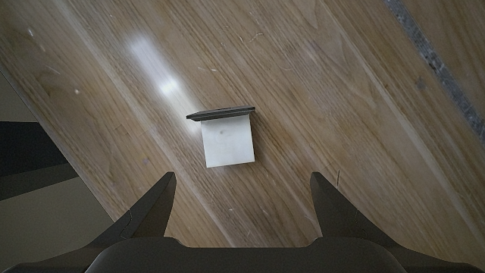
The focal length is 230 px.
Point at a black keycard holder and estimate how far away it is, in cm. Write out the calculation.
Pixel: (194, 117)
Opposite edges: (186, 118), (255, 108)
Apparent size = √((255 - 186)² + (118 - 108)²) = 70 px
Real size ≈ 6.2 cm
Depth = focal length · real size / apparent size = 230 · 6.2 / 70 = 20.4 cm
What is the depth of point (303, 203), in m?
0.305
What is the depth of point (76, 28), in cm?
28.8
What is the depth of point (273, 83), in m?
0.297
